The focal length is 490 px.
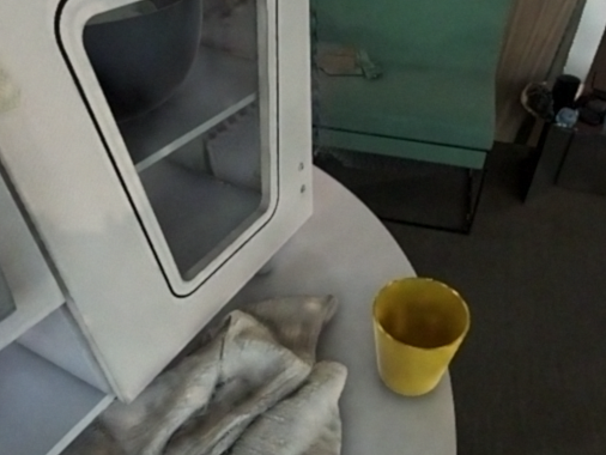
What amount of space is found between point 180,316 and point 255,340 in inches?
2.32

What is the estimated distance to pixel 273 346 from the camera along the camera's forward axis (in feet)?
1.24

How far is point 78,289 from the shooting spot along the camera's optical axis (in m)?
0.28

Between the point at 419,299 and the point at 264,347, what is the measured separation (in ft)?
0.46

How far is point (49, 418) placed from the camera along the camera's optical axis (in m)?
0.33

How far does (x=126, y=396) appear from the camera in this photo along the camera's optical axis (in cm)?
33.9

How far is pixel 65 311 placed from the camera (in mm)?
288

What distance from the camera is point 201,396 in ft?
1.16

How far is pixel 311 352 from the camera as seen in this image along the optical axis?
433 mm

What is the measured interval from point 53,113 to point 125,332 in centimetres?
14.4

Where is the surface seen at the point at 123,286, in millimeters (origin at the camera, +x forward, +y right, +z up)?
(306, -107, -38)

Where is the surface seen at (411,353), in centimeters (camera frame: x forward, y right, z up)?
(35.1, 8.2, -9.7)

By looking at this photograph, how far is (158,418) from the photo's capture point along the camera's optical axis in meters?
0.36

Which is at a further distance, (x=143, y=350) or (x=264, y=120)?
(x=264, y=120)

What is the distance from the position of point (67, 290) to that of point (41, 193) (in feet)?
0.19

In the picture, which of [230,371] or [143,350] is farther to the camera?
[230,371]
